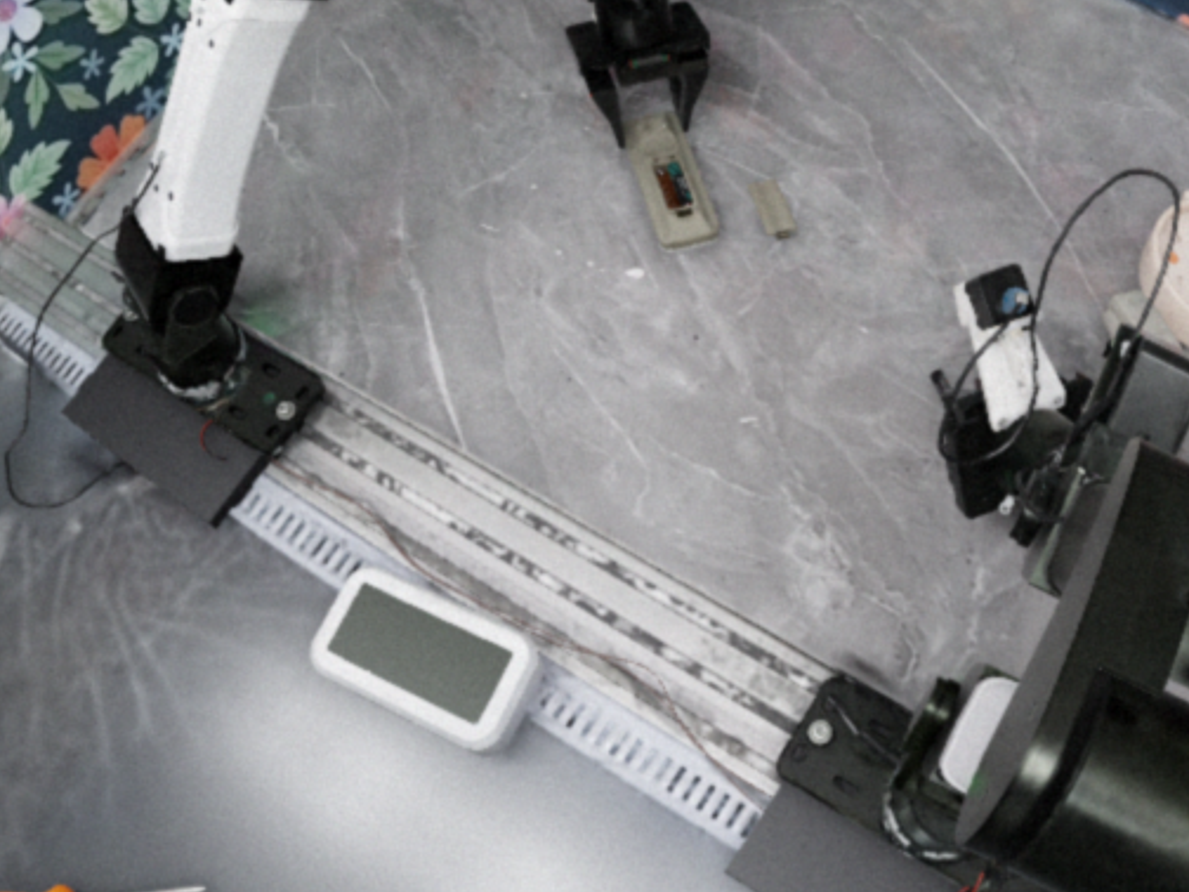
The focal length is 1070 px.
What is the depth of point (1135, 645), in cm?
23.4
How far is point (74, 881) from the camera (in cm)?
67.8
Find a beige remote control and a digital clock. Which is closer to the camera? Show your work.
Beige remote control: at (645, 140), depth ≈ 82.3 cm
Digital clock: at (380, 657), depth ≈ 65.6 cm
Compare the depths: 65.6 < 82.3
Closer: digital clock
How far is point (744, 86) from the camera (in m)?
0.856
